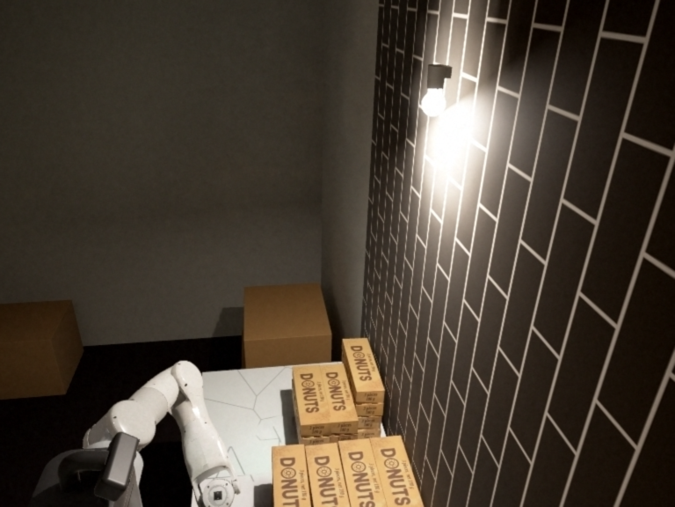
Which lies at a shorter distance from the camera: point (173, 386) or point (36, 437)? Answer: Point (173, 386)
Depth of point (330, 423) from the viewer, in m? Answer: 1.65 m
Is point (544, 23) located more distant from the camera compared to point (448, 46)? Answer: Nope
